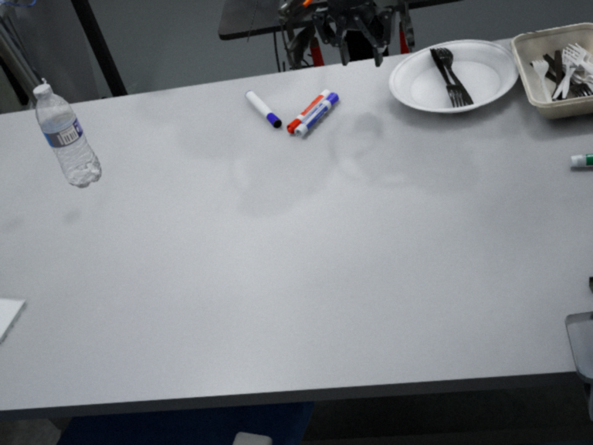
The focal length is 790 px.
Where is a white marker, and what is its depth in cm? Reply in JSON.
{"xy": [261, 108], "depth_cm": 145.0}
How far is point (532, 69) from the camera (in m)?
1.381
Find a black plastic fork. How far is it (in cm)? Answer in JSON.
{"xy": [445, 61], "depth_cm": 140.6}
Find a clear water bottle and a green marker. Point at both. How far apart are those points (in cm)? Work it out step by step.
Clear water bottle: pixel (58, 120), depth ~ 131.4 cm
Green marker: pixel (587, 158), depth ~ 116.3 cm
Offset in the image plane ~ 83.0 cm
Depth offset = 131.4 - 116.3 = 15.1 cm
Straight-line distance = sqrt(offset in the image plane**2 + depth offset**2) = sqrt(83.0**2 + 15.1**2) = 84.4 cm
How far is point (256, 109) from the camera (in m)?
1.467
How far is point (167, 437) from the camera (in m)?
1.328
